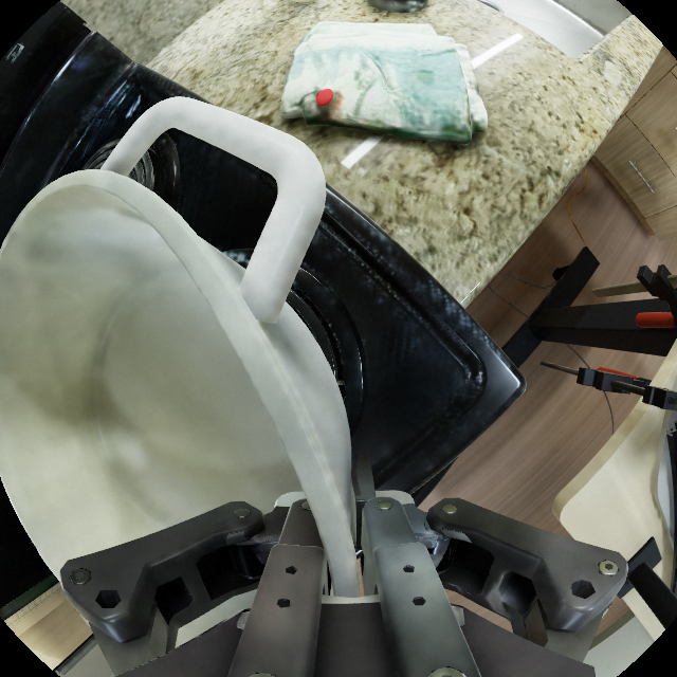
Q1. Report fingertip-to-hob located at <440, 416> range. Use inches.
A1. 3.7

